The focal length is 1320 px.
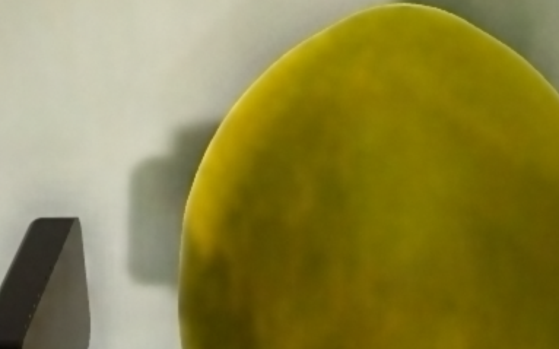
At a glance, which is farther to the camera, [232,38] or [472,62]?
[232,38]

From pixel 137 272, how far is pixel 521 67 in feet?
0.25

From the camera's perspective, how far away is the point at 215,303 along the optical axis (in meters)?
0.17

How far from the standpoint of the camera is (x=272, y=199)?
16.2 centimetres

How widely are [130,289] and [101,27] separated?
0.04 metres

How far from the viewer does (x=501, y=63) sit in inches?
6.61

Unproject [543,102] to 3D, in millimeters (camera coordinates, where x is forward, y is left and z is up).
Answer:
(168, -34, 9)

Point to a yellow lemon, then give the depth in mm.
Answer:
(393, 197), 156 mm

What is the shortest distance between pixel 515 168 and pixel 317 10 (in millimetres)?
57

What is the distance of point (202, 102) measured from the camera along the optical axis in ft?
0.68

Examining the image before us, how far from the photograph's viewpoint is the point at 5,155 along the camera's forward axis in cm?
20.8

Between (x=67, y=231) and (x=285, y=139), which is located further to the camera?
(x=67, y=231)

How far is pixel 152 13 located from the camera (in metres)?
0.20

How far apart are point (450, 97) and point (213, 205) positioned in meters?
0.03

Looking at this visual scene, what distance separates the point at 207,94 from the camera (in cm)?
20.8

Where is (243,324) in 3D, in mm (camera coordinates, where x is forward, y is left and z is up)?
(165, 5, -19)

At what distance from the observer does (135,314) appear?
8.59 inches
